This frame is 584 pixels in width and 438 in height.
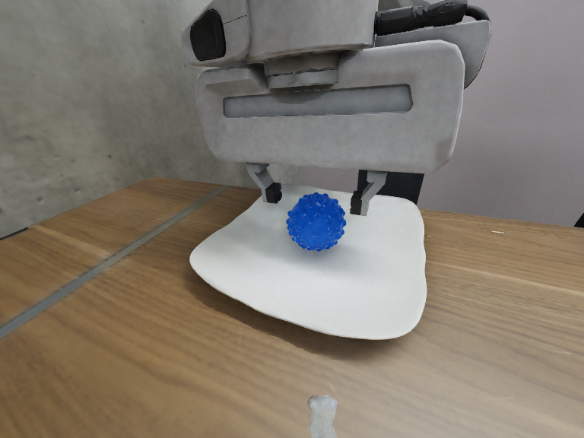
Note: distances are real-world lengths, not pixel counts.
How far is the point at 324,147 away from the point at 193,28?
0.117 m

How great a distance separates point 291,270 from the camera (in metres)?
0.209

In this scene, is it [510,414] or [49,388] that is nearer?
[510,414]

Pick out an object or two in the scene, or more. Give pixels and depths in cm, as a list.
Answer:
- blue spiky ball (313,226): 20.3 cm

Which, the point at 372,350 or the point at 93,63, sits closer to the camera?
the point at 372,350

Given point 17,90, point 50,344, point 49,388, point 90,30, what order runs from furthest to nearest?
point 90,30 → point 17,90 → point 50,344 → point 49,388

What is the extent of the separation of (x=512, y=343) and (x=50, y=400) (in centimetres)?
30.4

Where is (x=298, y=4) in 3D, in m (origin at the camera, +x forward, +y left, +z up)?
(0.108, -0.003, 0.107)

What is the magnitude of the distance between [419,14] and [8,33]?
51.9 cm

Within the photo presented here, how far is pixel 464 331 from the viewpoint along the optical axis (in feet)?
0.505

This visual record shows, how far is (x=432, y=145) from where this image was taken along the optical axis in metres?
0.137

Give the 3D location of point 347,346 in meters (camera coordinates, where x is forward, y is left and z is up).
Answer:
(0.152, -0.039, -0.089)

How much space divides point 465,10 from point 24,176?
0.551m

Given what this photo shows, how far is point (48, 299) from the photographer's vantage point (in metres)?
0.212

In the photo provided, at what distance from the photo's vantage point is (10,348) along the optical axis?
0.564 ft

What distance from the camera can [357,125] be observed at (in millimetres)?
148

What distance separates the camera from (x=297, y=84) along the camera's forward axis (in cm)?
13.8

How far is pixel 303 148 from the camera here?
0.565ft
